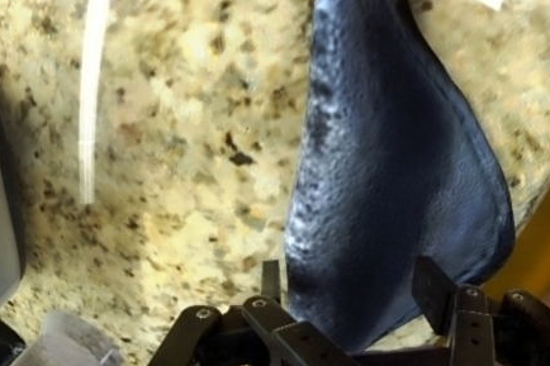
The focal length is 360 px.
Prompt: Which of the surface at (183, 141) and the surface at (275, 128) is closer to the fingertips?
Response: The surface at (275, 128).

